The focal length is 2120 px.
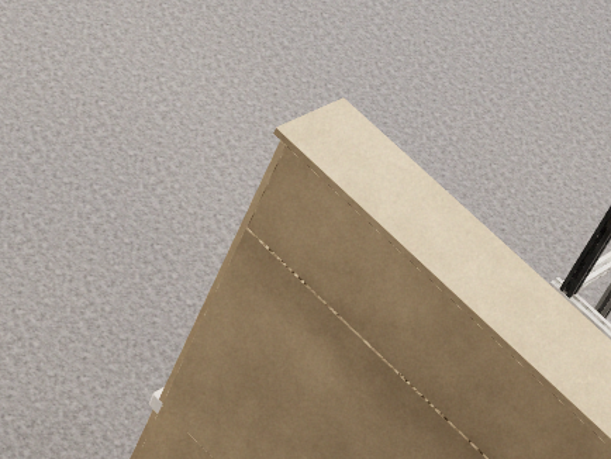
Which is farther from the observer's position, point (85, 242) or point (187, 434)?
point (85, 242)

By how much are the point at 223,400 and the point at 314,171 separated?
344 millimetres

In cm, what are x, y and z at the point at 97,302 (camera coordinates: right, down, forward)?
(-34.1, 11.9, 348.4)

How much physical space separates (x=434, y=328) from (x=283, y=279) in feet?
0.654

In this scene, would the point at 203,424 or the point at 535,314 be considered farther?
the point at 203,424

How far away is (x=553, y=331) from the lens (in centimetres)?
213.6

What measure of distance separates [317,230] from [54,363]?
4.009ft

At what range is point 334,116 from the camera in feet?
7.415

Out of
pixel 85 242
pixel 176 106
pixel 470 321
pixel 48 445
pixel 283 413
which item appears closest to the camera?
pixel 470 321

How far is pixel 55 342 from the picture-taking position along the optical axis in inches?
133.29

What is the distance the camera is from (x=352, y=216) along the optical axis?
218.0 centimetres

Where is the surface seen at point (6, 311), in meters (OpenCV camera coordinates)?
(-0.478, 0.132, 3.396)

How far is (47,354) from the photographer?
3.362 m

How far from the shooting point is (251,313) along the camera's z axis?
7.627ft

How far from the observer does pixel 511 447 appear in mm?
2141

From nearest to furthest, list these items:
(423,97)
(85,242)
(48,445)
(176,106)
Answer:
1. (48,445)
2. (85,242)
3. (176,106)
4. (423,97)

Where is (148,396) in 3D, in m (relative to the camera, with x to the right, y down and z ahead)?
(-0.249, 0.265, 3.374)

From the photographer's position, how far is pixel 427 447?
2.215 m

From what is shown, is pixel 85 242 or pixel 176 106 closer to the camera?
pixel 85 242

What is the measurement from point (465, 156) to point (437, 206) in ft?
6.291

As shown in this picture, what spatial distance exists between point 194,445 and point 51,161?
1318mm

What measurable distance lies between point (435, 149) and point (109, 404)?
1044 mm

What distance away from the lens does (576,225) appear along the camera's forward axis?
13.412ft
